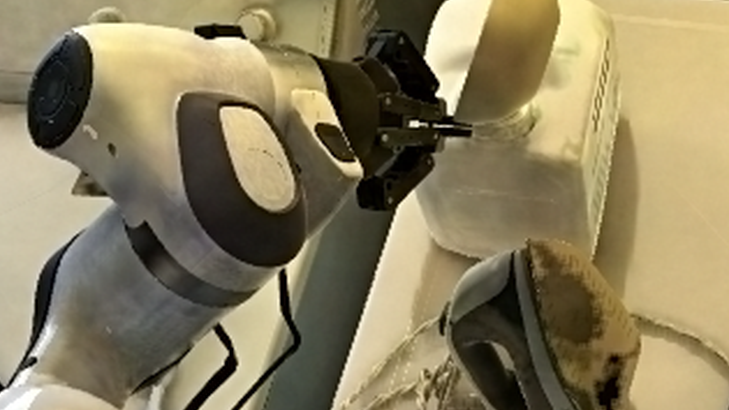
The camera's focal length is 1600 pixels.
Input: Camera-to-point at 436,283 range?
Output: 149.5 cm
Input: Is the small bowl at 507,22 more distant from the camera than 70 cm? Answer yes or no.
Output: Yes
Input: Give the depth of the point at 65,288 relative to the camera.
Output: 96.8 cm
